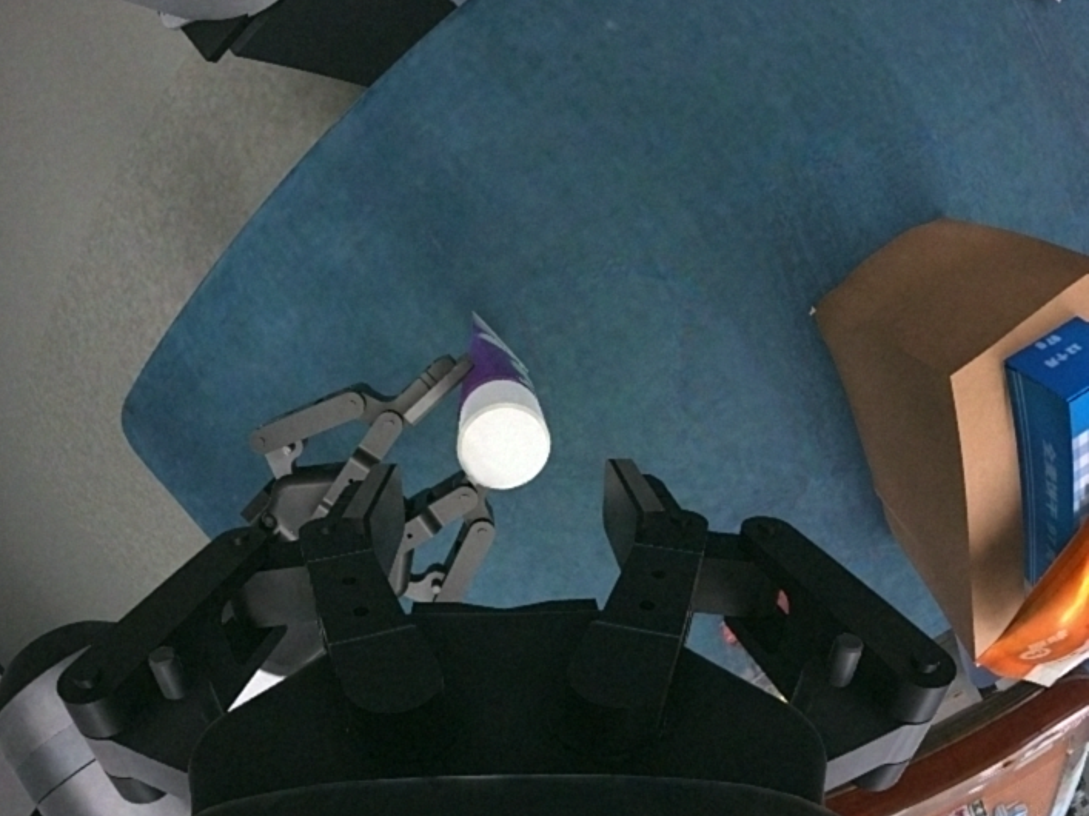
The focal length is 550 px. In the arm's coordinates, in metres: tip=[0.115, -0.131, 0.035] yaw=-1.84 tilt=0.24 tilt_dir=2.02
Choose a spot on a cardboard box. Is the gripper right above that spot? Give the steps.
Cardboard box: pixel (940, 327)
Going straight down, the gripper lands at: (522, 435)
Error right in the picture: about 0.200 m
Error up in the picture: about 0.032 m
Picture right, in the arm's axes = (cos(yaw), sin(yaw)) = (cos(-1.84), sin(-1.84)) = (-0.266, -0.964)
Picture up, in the arm's axes = (-sin(yaw), cos(yaw)) = (0.964, -0.266)
Move = error right * picture right + error up * picture up = 0.200 * (-0.266, -0.964) + 0.032 * (0.964, -0.266) = (-0.022, -0.201) m
Goal = tip + move = (0.115, -0.131) + (-0.022, -0.201) = (0.093, -0.332) m
Distance to move = sqrt((-0.022)^2 + (-0.201)^2) = 0.202 m
Lined up (within 0.02 m)? 0.202 >= 0.02, so no
